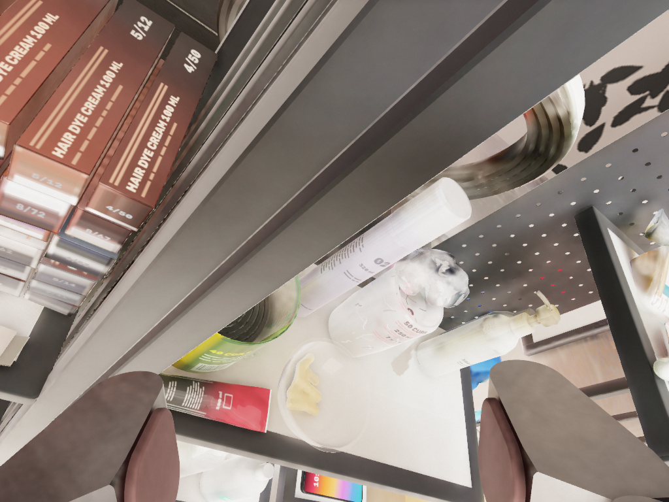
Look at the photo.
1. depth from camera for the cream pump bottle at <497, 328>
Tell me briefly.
About 0.623 m.
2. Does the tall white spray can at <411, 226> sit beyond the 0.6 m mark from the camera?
No
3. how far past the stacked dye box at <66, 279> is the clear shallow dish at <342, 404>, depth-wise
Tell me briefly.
by 0.213 m
